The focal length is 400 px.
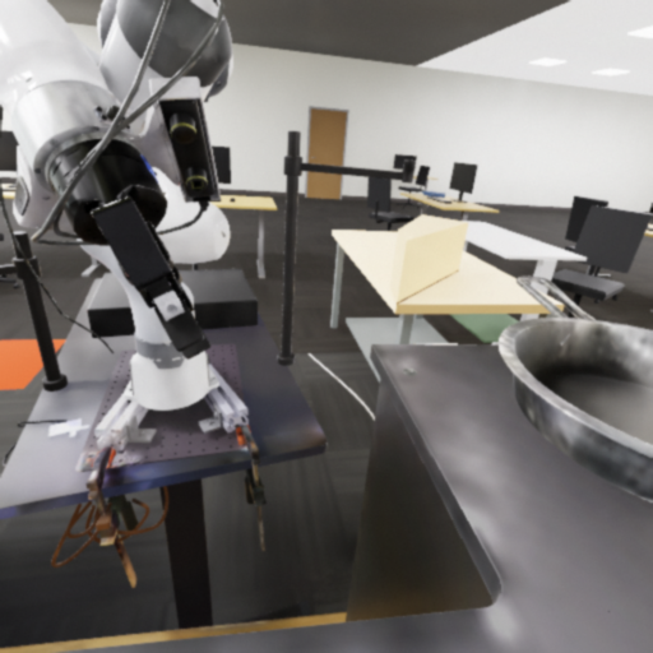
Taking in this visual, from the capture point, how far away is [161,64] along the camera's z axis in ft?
1.16

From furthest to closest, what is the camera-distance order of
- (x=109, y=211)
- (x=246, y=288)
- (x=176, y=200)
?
(x=246, y=288) > (x=176, y=200) > (x=109, y=211)

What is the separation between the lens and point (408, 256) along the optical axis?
1.58 m

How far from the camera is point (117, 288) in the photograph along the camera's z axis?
50.54 inches

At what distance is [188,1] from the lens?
337mm

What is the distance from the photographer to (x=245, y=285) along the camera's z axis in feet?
4.60

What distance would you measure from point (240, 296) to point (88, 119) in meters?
0.99

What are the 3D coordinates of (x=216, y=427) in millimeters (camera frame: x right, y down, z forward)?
(-220, 202, 798)

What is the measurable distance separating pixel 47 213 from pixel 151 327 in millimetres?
391

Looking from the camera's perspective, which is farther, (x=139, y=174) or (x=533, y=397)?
(x=139, y=174)

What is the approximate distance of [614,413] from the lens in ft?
0.58

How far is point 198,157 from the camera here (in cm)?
36.5

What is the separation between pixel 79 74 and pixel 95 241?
134 mm

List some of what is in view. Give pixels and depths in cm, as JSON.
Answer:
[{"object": "silver frying pan", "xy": [601, 383], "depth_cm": 20.4}, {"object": "cream upright panel", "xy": [434, 244], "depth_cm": 175.8}]

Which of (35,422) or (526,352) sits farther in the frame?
(35,422)

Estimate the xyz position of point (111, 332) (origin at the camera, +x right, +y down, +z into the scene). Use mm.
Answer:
(-626, 17, 1165)

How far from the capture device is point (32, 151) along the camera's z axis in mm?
305

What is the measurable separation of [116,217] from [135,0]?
208 millimetres
